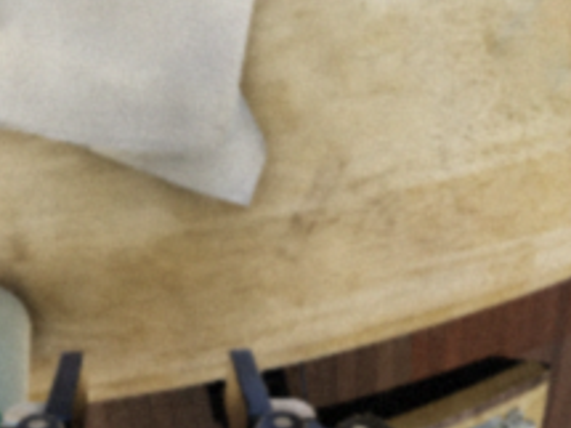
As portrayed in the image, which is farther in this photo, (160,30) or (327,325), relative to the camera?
(327,325)

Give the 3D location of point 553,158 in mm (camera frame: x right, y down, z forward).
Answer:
(207, -39, 387)

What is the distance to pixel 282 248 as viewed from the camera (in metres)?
0.339

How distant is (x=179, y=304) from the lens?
32.9 cm

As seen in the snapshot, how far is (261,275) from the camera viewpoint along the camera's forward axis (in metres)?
0.339

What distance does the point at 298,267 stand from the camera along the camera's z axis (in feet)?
1.132

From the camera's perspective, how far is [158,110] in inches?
10.92

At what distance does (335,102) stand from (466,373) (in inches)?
15.49

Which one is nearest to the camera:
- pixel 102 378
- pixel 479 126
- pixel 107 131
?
pixel 107 131

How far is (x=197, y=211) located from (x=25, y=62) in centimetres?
13.0

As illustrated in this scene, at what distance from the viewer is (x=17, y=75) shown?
24.5 cm

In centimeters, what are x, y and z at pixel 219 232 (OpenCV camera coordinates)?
(-3.9, 1.1, 32.4)

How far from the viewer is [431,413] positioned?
52.3 centimetres

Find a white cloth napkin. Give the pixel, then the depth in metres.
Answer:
[33,25], 0.239 metres

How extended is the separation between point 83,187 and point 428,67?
22.6 cm

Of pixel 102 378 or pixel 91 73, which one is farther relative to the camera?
pixel 102 378

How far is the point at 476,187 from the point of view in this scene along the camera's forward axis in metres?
0.370

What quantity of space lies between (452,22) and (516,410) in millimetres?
403
